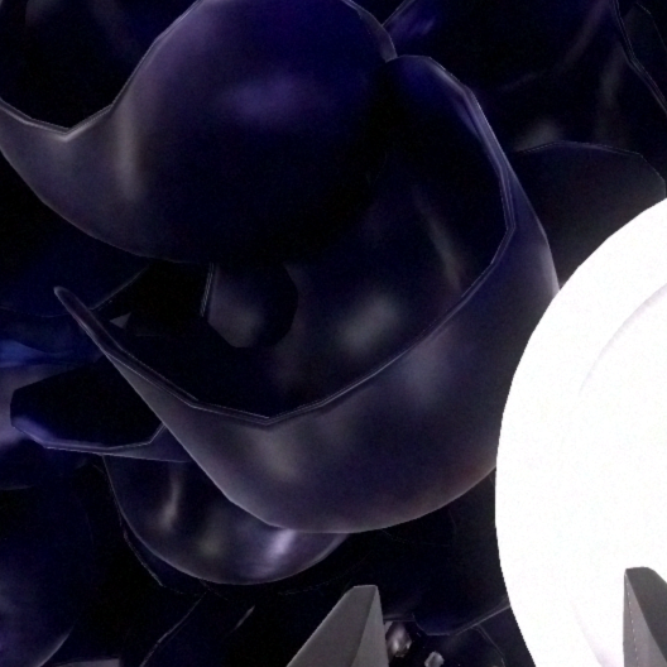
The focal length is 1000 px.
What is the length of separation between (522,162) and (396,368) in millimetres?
83

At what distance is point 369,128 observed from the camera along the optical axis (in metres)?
0.247

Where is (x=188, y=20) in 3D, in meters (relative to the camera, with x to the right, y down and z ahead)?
(-0.027, -0.062, 0.207)

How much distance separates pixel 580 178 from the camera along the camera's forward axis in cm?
24.8

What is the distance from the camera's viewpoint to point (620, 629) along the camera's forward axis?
0.476ft

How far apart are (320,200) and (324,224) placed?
2.5 cm

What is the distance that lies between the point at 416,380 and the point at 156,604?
29.2 cm

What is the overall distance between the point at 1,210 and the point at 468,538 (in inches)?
8.43

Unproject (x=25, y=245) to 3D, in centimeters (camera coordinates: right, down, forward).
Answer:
(-8.3, -2.4, 29.8)

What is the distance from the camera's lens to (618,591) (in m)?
0.145

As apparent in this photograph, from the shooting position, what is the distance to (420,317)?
0.907 feet

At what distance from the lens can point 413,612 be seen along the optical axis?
37.9 cm

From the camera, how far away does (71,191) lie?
0.239 meters

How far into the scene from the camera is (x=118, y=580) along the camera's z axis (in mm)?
484

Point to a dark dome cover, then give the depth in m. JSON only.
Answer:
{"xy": [265, 91], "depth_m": 0.224}
